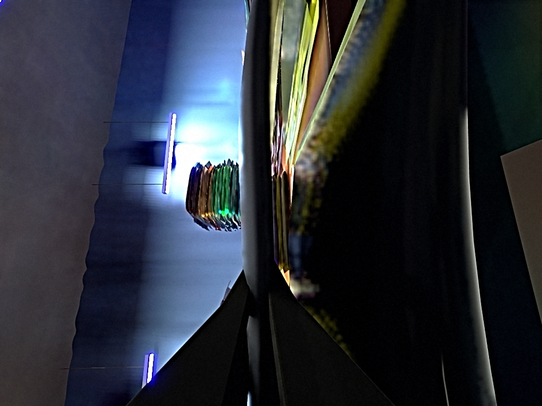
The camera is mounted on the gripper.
Prompt: camera-to-spot at column 498, row 150 minus camera-to-spot at column 261, row 36?
A: 5.7 inches B: 10.9 inches
Response: B

Prompt: Along the viewing direction, how far away is the spot at column 419, row 316?
A: 2.6 inches B: 1.5 inches
Response: A

Prompt: From the camera, how far is the spot at column 270, row 67?
A: 3.5 inches B: 1.8 inches
Response: A

Prompt: Find the distance between the spot at column 430, row 281 and the camera.
A: 0.9 inches B: 2.5 inches C: 1.5 inches D: 0.5 inches
Response: B

Prompt: How far off is the spot at column 447, row 8 from whoever took this picture?
A: 2.7 inches B: 1.7 inches C: 1.1 inches
Response: A

Prompt: Is the spot at column 487, row 68 less than 8 inches away from where the picture was taken?
A: No B: Yes
Response: A

